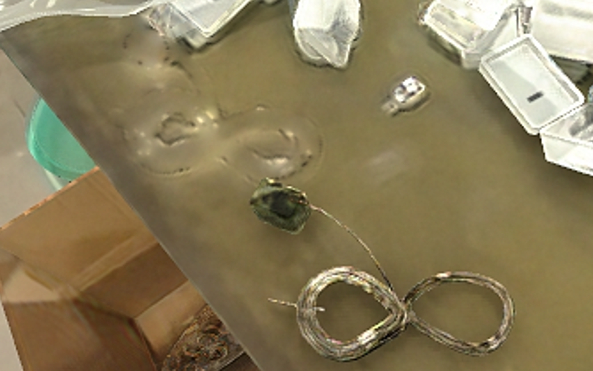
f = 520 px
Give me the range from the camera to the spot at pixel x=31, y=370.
approx. 55.8 centimetres
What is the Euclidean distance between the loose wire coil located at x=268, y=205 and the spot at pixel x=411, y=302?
approx. 4.3 centimetres
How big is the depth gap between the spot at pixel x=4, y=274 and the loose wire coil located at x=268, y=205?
approx. 49.2 centimetres
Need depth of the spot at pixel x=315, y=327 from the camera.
approx. 12.2 centimetres
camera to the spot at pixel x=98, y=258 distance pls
approx. 74.8 centimetres
